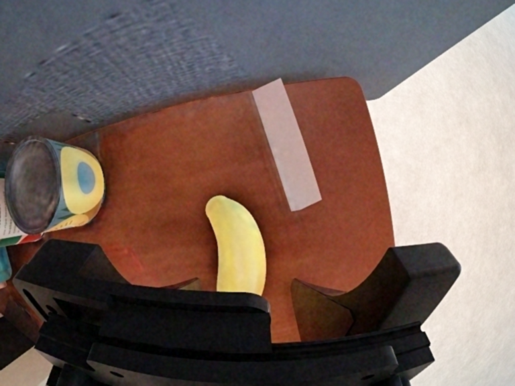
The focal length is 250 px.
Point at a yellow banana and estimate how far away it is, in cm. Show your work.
Position in the image: (250, 260)
Edges: (218, 248), (263, 242)
Size in the image = √((263 - 218)² + (248 - 242)²) = 45 px
Real size ≈ 2.9 cm
Depth = focal length × real size / size in the image = 250 × 2.9 / 45 = 16.1 cm
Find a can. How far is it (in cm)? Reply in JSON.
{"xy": [70, 191], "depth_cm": 12.5}
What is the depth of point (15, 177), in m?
0.116
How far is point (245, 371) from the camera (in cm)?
2.8
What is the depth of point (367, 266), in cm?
17.5
